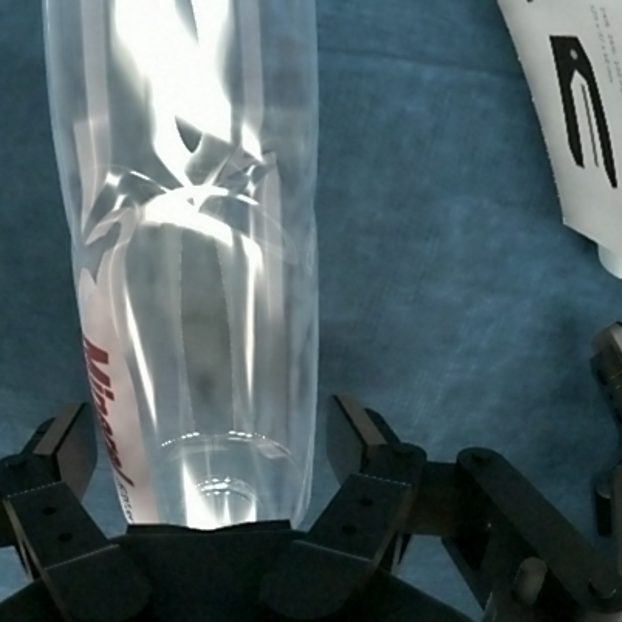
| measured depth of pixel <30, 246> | 14.0 centimetres |
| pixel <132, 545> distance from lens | 7.7 centimetres |
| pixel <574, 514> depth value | 25.6 centimetres |
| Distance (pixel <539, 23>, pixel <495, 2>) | 2.2 centimetres |
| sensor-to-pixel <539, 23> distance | 12.1 centimetres |
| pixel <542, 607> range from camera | 7.1 centimetres |
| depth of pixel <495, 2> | 13.5 centimetres |
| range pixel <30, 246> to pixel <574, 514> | 30.8 centimetres |
